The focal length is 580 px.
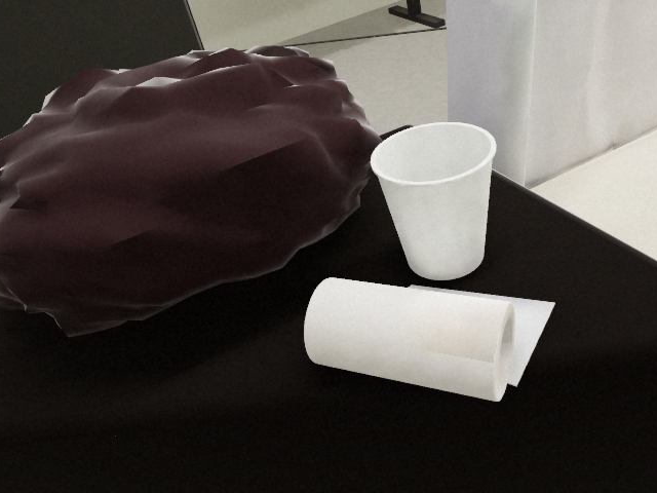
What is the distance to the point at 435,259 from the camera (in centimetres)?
36.2

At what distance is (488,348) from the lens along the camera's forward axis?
0.871 feet

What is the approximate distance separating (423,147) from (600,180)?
1.063 ft

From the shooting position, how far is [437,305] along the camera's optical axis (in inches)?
11.28

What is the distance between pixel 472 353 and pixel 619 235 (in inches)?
13.48

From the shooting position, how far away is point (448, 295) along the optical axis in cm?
29.5

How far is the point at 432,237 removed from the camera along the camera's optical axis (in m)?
0.35

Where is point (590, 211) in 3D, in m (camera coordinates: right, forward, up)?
(0.266, 0.573, 0.036)

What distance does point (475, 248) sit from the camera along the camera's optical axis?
36.3 cm

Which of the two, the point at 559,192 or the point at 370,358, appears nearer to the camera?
the point at 370,358

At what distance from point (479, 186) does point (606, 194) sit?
326mm

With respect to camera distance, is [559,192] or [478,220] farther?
[559,192]

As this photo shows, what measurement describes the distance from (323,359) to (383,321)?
4.5cm

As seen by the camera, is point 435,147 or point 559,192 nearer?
point 435,147

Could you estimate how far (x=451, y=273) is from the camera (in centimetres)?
37.0

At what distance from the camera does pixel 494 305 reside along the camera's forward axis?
279 millimetres

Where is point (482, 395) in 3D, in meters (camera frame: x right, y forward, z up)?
(0.075, 0.277, -0.073)
